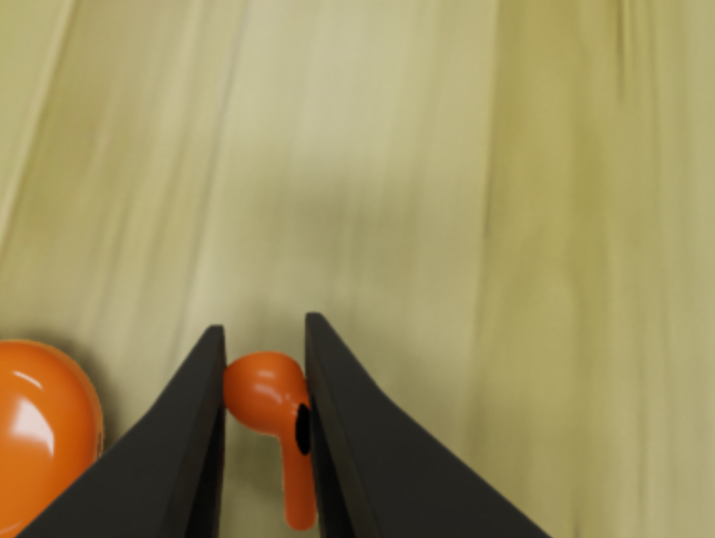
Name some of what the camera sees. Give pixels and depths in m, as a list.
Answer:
- orange earbud (281, 388): 0.107 m

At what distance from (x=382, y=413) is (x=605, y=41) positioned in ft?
0.539

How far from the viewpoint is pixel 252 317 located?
0.158m

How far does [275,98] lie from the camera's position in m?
0.164

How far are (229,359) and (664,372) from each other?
0.398 ft

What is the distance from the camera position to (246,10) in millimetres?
164

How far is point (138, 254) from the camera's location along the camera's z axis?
0.153 metres

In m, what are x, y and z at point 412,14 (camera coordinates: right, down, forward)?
(0.017, -0.085, 0.175)

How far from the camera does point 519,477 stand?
17.0 cm

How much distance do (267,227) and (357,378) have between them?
0.086 metres

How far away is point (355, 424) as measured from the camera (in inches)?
2.84

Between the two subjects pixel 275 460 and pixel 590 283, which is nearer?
pixel 275 460

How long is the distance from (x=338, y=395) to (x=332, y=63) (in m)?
0.122

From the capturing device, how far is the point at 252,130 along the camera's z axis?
162mm

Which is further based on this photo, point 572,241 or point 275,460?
point 572,241

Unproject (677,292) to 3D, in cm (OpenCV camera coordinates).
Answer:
(8.8, 0.4, 18.3)

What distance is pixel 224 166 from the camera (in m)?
0.159
